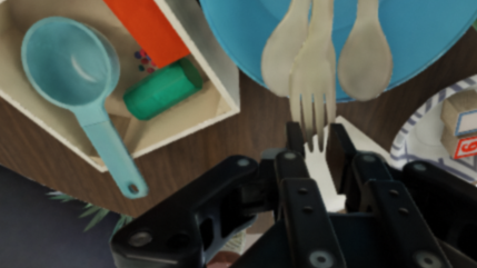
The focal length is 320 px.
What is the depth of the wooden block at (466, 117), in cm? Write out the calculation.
True size ≈ 4.1 cm
Edges: (460, 92), (470, 132)
Apparent size = √((470 - 460)² + (132 - 92)²) = 41 px
Depth = focal length · true size / apparent size = 320 · 4.1 / 41 = 32.0 cm
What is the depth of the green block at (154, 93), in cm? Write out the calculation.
True size ≈ 6.5 cm
Edges: (128, 109), (196, 69)
Apparent size = √((196 - 128)² + (109 - 69)²) = 79 px
Depth = focal length · true size / apparent size = 320 · 6.5 / 79 = 26.3 cm
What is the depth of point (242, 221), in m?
0.123
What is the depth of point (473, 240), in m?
0.115
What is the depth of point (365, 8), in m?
0.207
